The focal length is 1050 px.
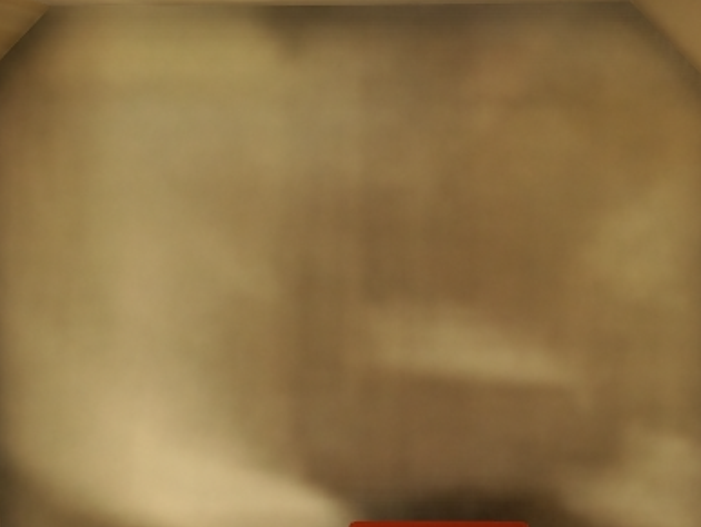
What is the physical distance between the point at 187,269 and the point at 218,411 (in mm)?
25

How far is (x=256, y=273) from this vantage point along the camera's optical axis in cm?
17.8

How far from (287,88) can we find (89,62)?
1.26 inches

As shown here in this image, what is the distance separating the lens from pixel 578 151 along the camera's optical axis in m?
0.17

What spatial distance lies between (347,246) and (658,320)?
0.177ft

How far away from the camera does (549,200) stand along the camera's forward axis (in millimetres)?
173

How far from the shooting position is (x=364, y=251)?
17.7cm

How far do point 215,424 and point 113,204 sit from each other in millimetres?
41

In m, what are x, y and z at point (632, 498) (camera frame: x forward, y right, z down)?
(0.179, 0.049, 0.041)

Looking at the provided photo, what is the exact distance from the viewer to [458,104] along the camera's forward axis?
0.17 meters

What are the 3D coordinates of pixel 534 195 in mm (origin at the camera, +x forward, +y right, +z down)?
(173, 31, -11)

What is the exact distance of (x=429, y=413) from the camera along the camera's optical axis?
0.588 feet

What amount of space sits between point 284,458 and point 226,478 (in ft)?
0.04

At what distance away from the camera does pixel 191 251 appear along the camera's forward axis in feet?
0.59

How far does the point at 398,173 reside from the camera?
0.573 ft

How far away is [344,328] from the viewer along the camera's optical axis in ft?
0.59

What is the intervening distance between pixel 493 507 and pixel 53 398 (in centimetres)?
7.8

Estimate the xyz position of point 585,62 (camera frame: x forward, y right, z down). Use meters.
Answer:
(0.170, 0.038, -0.033)
